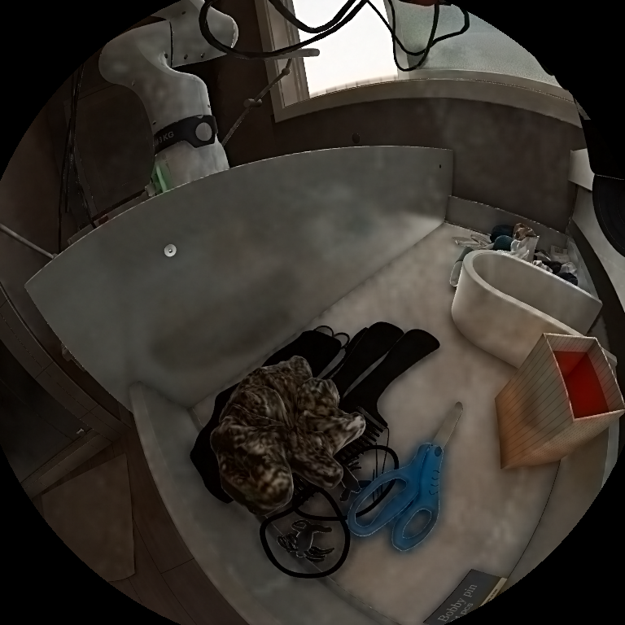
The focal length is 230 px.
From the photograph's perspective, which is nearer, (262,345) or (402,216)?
(262,345)

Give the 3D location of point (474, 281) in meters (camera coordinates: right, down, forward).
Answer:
(0.162, -0.031, 0.194)

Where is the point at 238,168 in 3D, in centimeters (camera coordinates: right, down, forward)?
(-5.6, -11.0, 14.8)

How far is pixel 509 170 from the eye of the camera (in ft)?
1.077

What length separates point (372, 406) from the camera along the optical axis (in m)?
0.183

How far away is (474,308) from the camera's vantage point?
20.1cm

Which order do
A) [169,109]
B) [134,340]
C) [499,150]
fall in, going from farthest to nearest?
[499,150]
[169,109]
[134,340]

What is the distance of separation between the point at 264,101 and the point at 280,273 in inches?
40.85

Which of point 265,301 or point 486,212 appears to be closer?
point 265,301

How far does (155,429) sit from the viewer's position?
12.2 centimetres

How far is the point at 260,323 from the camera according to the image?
0.755ft

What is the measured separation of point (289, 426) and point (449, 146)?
2.182 feet

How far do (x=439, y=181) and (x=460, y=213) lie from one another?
0.382 ft

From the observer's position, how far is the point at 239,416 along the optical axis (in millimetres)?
137

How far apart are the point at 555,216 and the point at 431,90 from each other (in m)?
0.420

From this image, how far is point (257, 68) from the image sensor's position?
1.974 ft

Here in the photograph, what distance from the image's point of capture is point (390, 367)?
0.210m

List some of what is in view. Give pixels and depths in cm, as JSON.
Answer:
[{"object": "black comb", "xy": [386, 371], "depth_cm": 20.8}, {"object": "hair tie", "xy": [307, 497], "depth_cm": 12.6}, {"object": "wooden box", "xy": [533, 416], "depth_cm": 9.7}, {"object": "blue scissors", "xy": [427, 498], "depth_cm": 11.2}]
